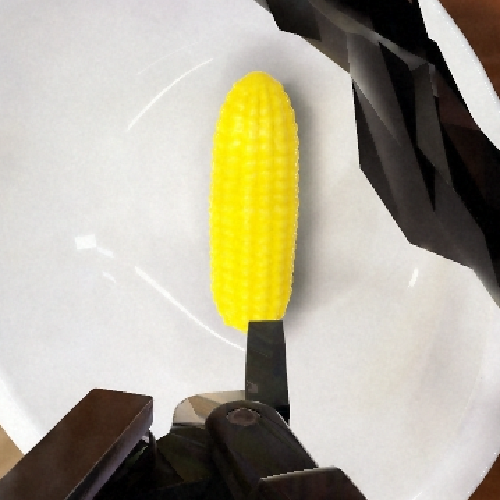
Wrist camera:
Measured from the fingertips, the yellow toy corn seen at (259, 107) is 11.6 cm away.
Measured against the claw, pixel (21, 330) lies left.
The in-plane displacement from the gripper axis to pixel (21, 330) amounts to 11.6 cm left and 4.6 cm down.
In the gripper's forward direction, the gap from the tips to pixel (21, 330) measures 12.2 cm.
